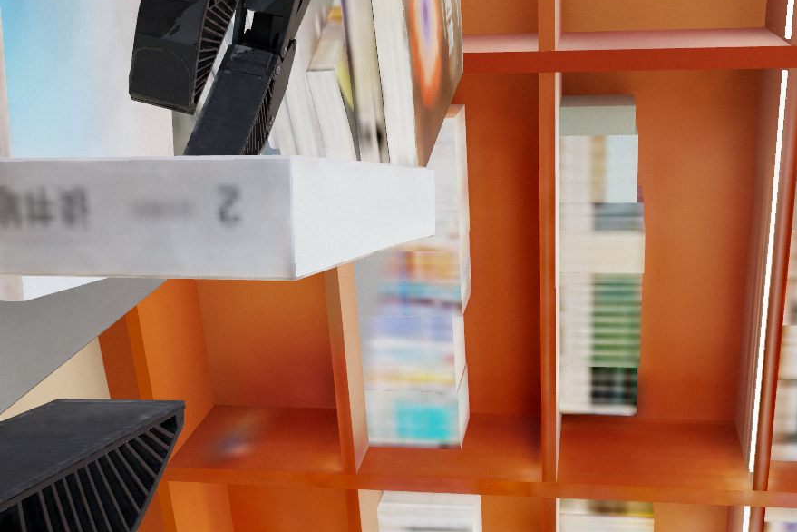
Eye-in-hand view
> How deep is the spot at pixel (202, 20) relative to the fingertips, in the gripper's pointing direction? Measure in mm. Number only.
170
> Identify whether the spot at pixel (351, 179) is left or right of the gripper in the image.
right
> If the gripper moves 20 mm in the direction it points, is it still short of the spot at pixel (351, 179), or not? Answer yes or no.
Yes.
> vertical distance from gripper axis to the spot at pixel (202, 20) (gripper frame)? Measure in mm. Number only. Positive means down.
-65
